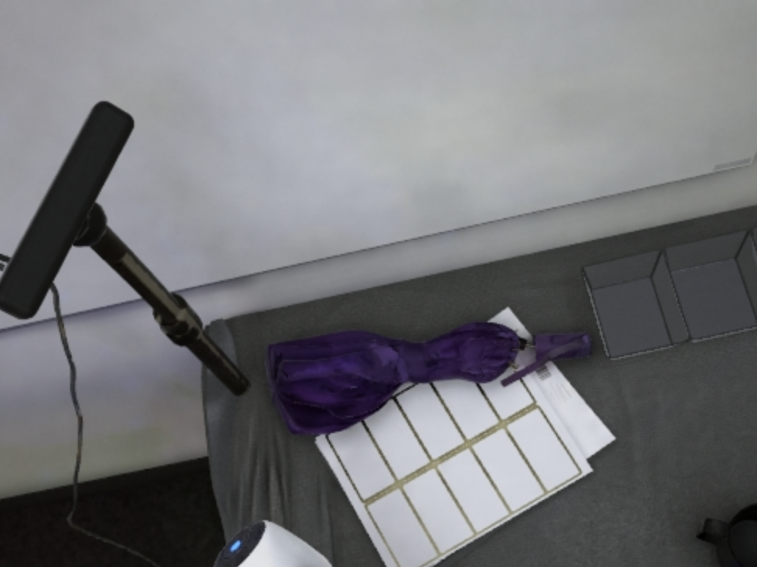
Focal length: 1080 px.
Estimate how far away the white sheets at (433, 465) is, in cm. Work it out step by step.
Actual size ≈ 27.7 cm
Edges: (356, 510), (547, 401)
Size in pixels = √((547 - 356)² + (510 - 401)²) = 220 px
Distance = focal length × actual size / size in pixels = 1080 × 27.7 / 220 = 136.0 cm
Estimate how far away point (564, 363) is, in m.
1.38
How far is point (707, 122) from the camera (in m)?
1.18
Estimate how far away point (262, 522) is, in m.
1.02
